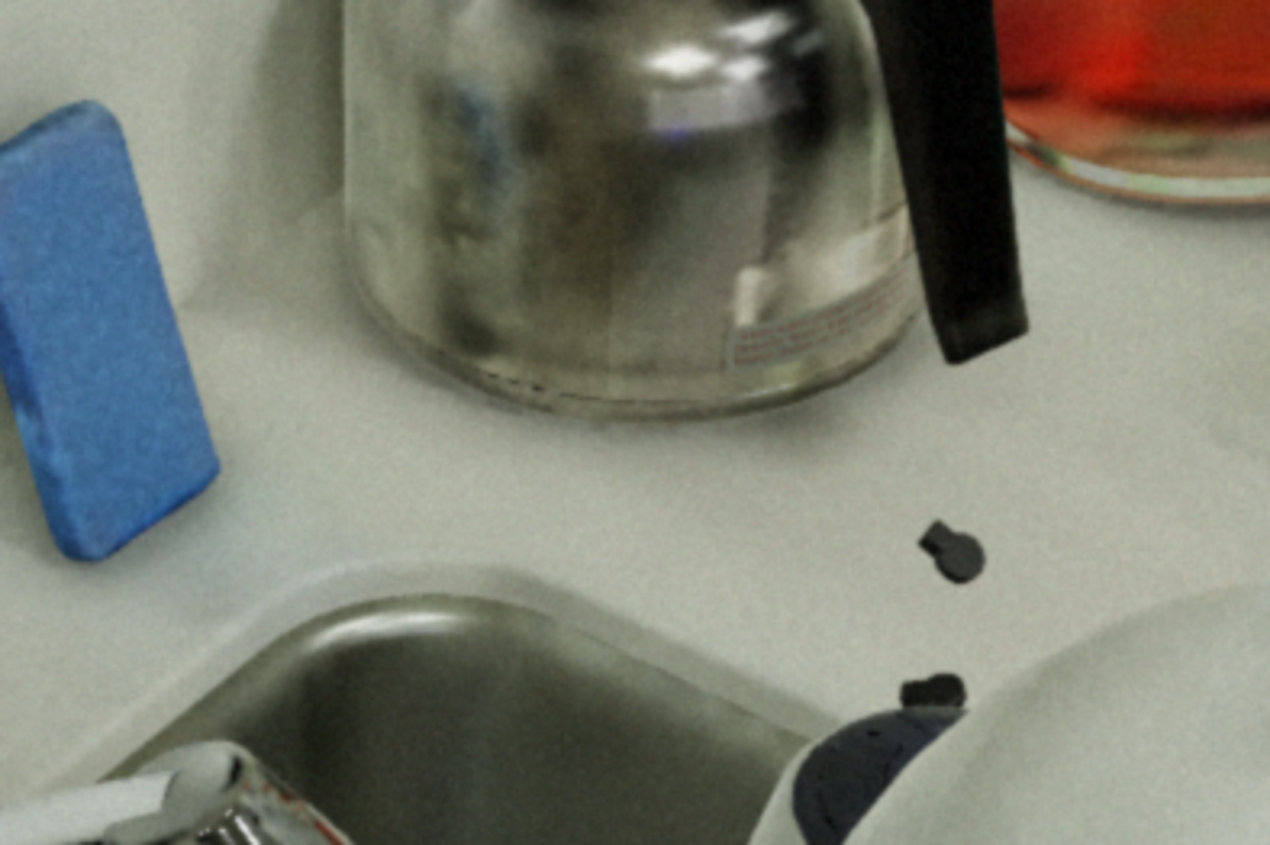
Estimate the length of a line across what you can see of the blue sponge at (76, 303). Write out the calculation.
Physical size ≈ 10.8 cm
Endpoints: (22, 129), (147, 528)
Apparent size = √((147 - 22)² + (528 - 129)²) = 418 px
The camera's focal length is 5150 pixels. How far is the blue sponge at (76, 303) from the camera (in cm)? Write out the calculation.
Depth = focal length · physical size / apparent size = 5150 · 10.8 / 418 = 133.1 cm
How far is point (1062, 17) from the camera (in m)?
1.484
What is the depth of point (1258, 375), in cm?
137.3
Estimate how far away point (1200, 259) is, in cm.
141.6
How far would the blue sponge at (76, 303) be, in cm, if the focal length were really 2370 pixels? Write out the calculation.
Depth = focal length · physical size / apparent size = 2370 · 10.8 / 418 = 61.2 cm
